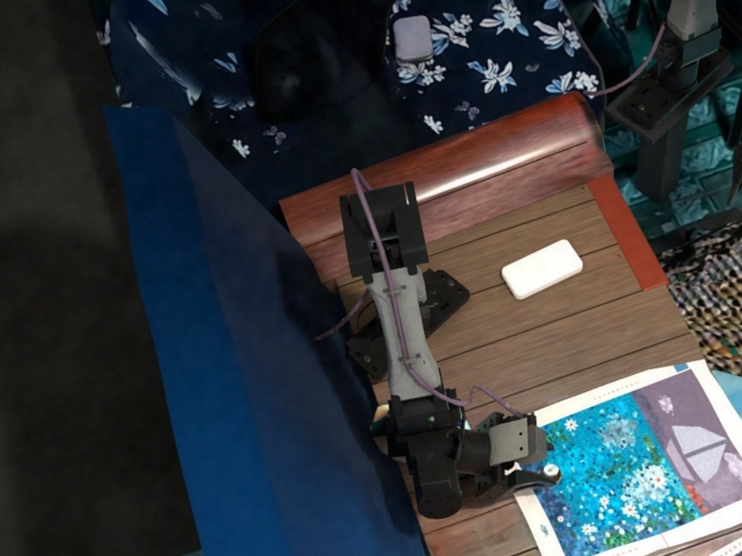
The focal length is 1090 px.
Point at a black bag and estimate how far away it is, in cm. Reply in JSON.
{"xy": [295, 45], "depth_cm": 183.1}
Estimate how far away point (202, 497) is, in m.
1.089
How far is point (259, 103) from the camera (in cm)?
188.4
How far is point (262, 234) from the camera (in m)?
1.540
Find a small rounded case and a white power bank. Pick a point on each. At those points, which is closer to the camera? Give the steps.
Small rounded case: pixel (415, 29), depth ≈ 191.8 cm
White power bank: pixel (559, 259), depth ≈ 168.2 cm
Comparison: 168.2 < 191.8
Closer: white power bank
